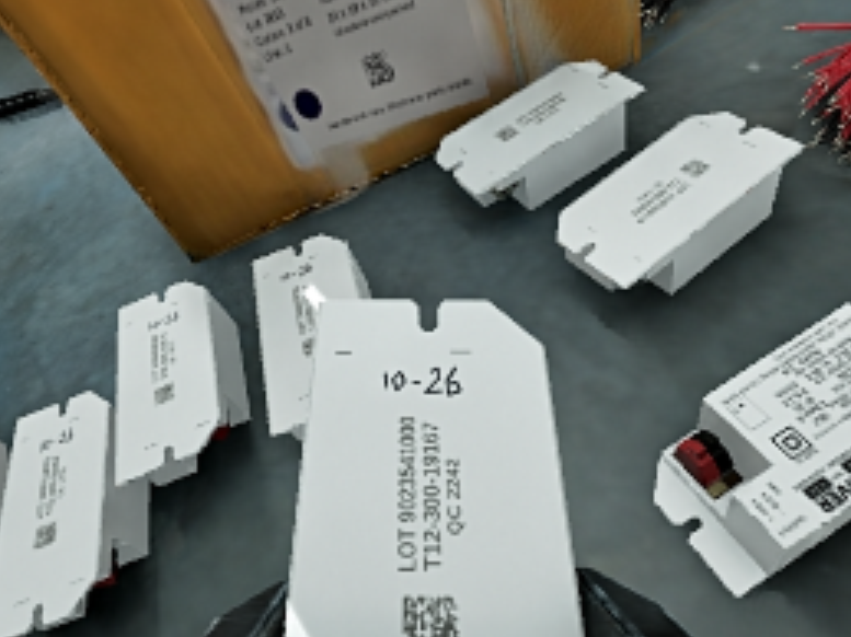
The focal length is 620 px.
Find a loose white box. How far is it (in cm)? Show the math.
Pixel: (579, 123)
Opposite edges: (463, 188), (636, 82)
Size in pixels = √((636 - 463)² + (188 - 82)²) = 203 px
Real size ≈ 8.4 cm
Depth = focal length × real size / size in pixels = 620 × 8.4 / 203 = 25.7 cm
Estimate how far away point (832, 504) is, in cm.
14.4
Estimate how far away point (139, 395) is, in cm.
22.6
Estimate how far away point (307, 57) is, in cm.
24.6
